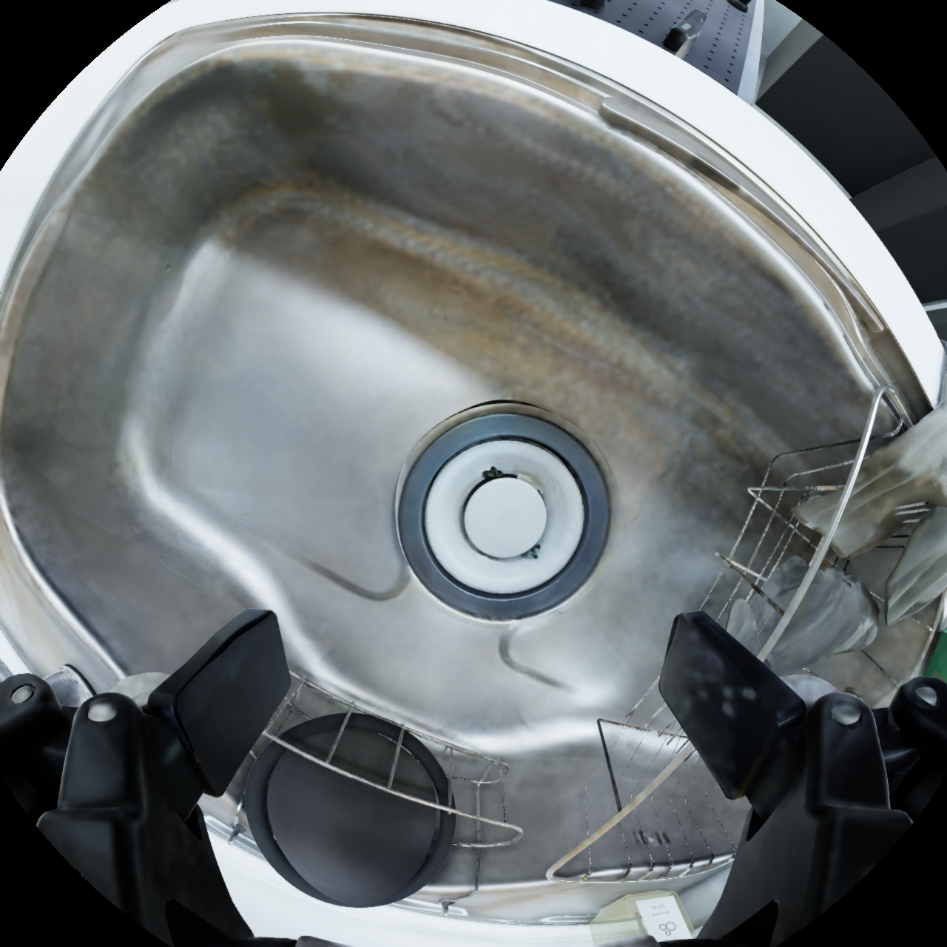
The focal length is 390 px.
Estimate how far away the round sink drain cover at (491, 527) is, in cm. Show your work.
True size ≈ 14.4 cm
Opposite edges: (447, 572), (560, 459)
Apparent size = √((560 − 447)² + (572 − 459)²) = 160 px
Distance = focal length × true size / apparent size = 390 × 14.4 / 160 = 35.1 cm
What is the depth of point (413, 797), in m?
0.199
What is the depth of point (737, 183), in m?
0.101
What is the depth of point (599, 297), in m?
0.249
